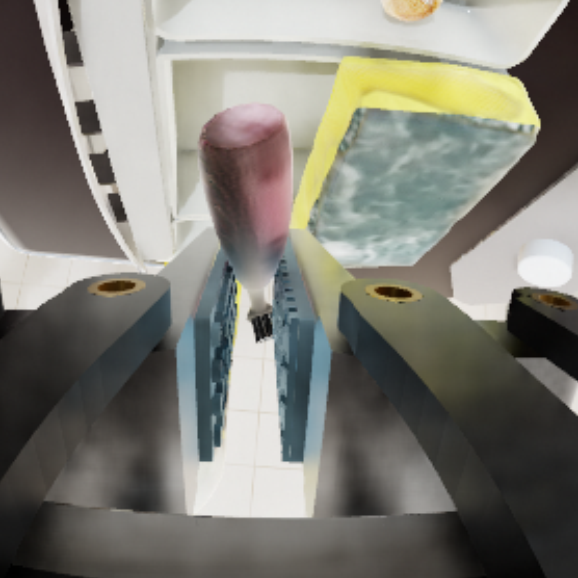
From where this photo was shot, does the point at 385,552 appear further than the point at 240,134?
No

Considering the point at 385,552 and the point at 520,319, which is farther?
the point at 520,319

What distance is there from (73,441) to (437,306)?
34 mm

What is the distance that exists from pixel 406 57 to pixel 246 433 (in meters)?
1.233

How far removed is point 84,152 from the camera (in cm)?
14.8

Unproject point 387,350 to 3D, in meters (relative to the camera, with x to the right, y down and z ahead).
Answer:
(0.008, 0.005, 0.036)

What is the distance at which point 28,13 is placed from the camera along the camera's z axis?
0.168 m

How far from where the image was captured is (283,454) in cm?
6.4

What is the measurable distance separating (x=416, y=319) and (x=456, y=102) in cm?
11.7

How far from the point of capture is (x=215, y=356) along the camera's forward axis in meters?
0.064

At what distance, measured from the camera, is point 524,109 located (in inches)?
5.43

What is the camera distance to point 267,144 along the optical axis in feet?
0.143

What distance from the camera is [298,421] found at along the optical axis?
6.1 cm

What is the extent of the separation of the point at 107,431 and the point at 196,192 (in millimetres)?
194

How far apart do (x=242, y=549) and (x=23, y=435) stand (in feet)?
0.042

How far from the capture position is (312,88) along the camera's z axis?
0.656ft

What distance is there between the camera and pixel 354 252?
219 millimetres

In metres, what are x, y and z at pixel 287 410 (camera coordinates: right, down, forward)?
(0.000, 0.016, 0.062)

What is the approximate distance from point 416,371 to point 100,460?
3.5 centimetres

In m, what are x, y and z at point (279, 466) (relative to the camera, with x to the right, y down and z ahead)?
(-0.022, 0.488, 1.252)

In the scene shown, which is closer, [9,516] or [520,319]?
[9,516]
